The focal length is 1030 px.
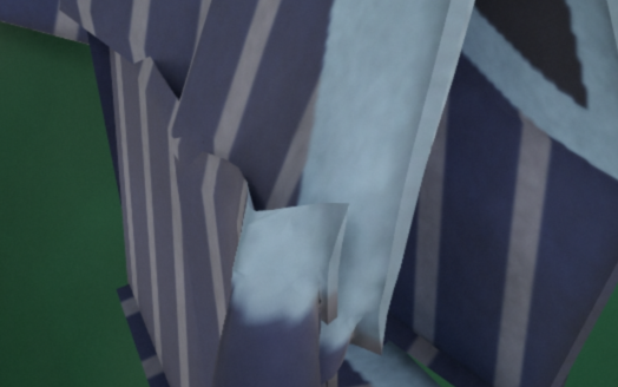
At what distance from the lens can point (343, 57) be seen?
144mm

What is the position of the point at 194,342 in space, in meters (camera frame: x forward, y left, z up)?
(0.205, 0.023, -0.030)

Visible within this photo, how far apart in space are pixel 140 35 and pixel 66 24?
108 millimetres

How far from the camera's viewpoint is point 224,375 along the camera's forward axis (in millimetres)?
113

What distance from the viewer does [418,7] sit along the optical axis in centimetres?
13.4

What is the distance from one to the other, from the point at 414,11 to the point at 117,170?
0.148 meters

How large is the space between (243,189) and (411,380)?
0.113m

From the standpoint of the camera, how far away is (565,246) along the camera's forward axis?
7.73 inches

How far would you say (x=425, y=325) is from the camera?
9.59 inches

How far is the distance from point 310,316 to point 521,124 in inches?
3.53

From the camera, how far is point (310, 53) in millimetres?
152

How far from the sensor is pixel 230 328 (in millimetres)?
116

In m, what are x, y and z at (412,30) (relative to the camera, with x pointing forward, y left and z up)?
(0.134, -0.013, 0.021)

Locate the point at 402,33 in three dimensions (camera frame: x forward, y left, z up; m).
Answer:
(0.135, -0.012, 0.021)

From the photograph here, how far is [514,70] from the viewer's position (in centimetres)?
18.3

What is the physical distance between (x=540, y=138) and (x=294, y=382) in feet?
0.312

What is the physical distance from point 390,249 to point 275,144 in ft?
0.118

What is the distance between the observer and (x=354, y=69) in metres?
0.141
